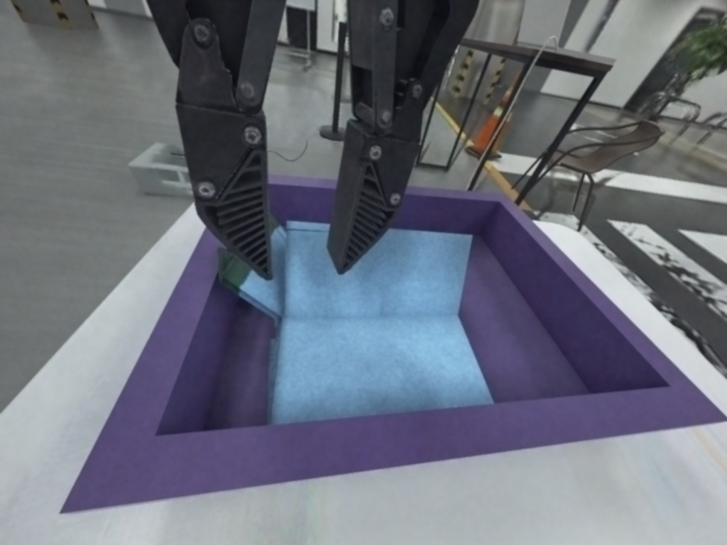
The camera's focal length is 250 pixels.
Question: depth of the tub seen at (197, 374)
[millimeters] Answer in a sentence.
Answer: The camera's distance to the tub seen at (197, 374) comes out to 148 millimetres.

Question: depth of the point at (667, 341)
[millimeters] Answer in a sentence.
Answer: The camera's distance to the point at (667, 341) comes out to 277 millimetres.

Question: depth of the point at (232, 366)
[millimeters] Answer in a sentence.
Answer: The camera's distance to the point at (232, 366) comes out to 187 millimetres.

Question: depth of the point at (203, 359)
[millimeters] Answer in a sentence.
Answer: The camera's distance to the point at (203, 359) comes out to 157 millimetres.

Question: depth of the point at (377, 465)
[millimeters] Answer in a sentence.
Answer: The camera's distance to the point at (377, 465) comes out to 114 millimetres.

